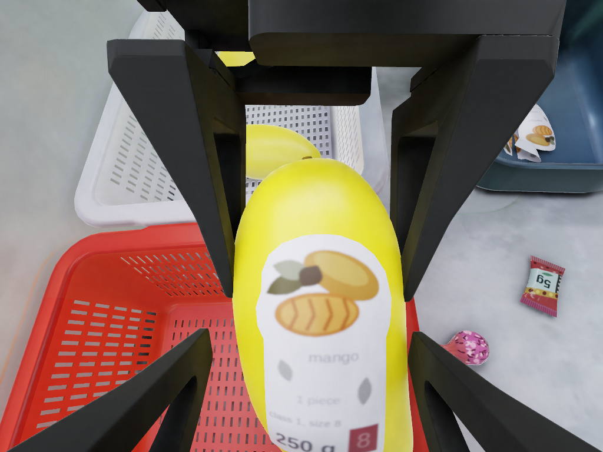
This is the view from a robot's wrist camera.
Prompt: Is the gap between the camera and the yellow mango at (343, 209) smaller than 1.8 inches? Return a boolean.
Response: False

Prompt: How far do you reckon the red plastic basket at (89, 257) is from the red candy packet at (539, 295), in inches?
Response: Approx. 14.8 inches.

Prompt: What's the distance from my viewpoint to the white sticker at (529, 153), in inches?
Response: Approx. 12.4 inches.

Prompt: Depth check: which is nearer the camera, the red candy packet at (539, 295) or the spot at (544, 59)?
Response: The spot at (544, 59).

Prompt: Say the depth of the white plastic basket at (96, 186). (in inches)
Response: Approx. 10.3 inches.

Prompt: How far apart are the spot at (316, 389) and the white sticker at (529, 153) in real space, point to point, in inches?
Response: Approx. 13.9 inches.

